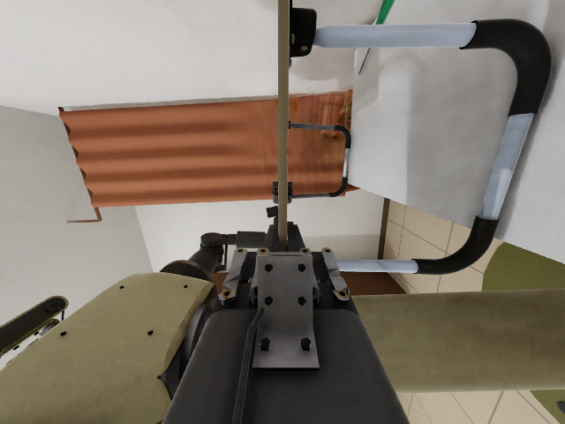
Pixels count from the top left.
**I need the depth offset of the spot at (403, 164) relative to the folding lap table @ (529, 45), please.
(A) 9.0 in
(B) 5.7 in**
A

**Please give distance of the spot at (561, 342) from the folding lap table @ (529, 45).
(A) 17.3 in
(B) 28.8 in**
A

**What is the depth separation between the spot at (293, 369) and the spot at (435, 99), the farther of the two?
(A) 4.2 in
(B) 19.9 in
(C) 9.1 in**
C

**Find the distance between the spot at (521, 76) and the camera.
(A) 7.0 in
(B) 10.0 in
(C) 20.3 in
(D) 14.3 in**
A

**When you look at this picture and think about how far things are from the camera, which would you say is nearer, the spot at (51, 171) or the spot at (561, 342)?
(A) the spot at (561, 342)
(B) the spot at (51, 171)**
A

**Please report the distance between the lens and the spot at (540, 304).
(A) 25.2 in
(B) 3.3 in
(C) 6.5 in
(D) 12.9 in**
D

